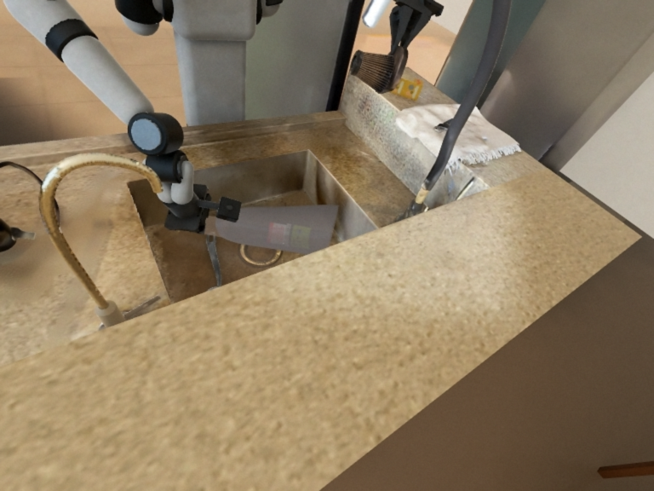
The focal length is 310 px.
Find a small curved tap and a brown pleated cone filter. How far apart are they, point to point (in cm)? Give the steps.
Small curved tap: at (62, 168), depth ≈ 24.8 cm
Brown pleated cone filter: at (391, 68), depth ≈ 62.1 cm
Offset in the image plane ≈ 44.4 cm
Depth offset = 62.1 − 24.8 = 37.3 cm
Total distance = √(offset in the image plane² + depth offset²) = √(44.4² + 37.3²) = 58.0 cm
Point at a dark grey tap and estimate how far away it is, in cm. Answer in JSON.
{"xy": [482, 72], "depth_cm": 46.3}
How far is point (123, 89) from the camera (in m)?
0.466
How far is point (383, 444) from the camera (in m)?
1.352
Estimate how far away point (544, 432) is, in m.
1.532
